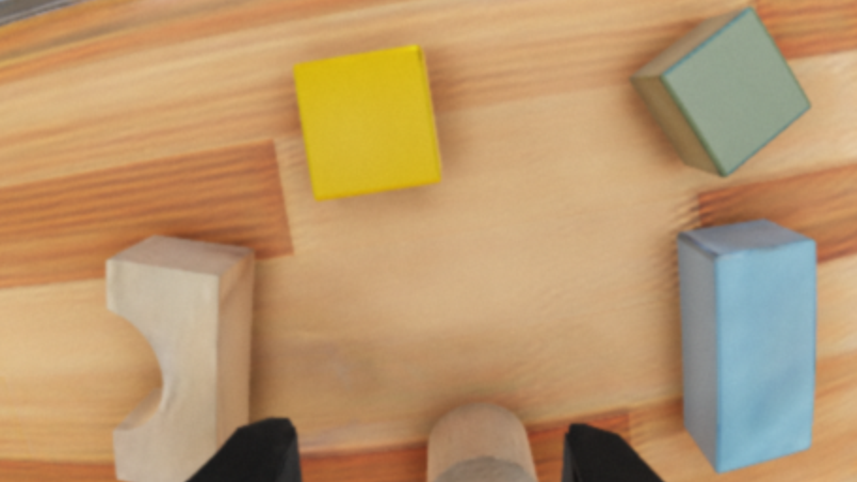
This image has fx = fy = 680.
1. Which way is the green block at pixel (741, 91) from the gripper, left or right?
Right
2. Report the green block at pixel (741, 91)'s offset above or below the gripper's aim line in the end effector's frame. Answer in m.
Up by 0.075 metres
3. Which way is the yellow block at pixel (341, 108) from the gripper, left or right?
Left
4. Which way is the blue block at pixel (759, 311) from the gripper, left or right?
Right
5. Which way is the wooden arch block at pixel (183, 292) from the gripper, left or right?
Left
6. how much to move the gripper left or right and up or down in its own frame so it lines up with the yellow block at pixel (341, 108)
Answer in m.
Left by 0.019 metres / up by 0.070 metres
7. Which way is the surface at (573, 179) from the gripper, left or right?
Right
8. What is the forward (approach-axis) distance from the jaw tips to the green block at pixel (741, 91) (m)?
Around 0.029 metres
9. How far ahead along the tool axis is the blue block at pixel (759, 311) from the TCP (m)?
Around 0.026 metres
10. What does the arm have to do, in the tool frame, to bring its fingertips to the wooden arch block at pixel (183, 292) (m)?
Left by 0.057 metres / up by 0.028 metres / forward by 0.026 metres
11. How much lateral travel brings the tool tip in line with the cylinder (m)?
Right by 0.008 metres
